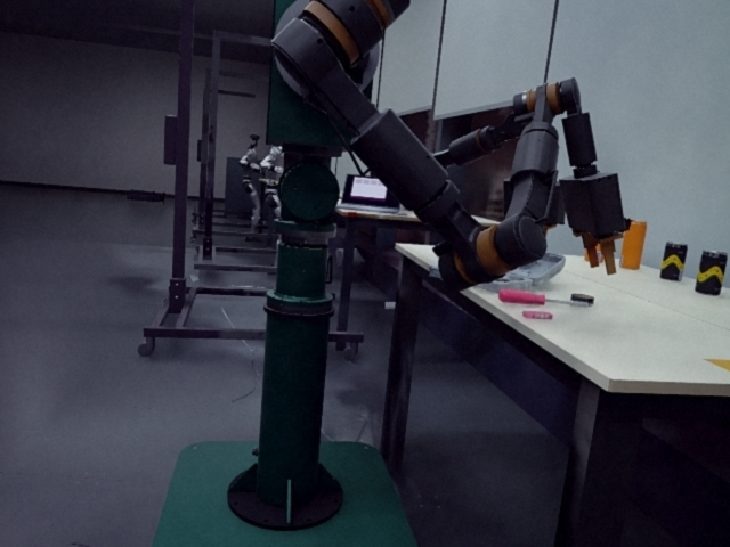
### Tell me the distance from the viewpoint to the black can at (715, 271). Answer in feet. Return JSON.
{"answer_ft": 4.3}

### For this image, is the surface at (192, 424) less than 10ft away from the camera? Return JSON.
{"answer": true}

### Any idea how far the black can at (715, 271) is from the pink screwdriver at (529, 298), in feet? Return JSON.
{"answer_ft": 1.9}

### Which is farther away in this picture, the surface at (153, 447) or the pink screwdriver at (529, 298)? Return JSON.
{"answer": "surface at (153, 447)"}

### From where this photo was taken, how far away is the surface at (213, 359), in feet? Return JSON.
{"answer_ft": 9.0}

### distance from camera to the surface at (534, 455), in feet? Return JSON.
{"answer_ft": 6.8}

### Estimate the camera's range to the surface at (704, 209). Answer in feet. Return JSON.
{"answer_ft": 5.5}

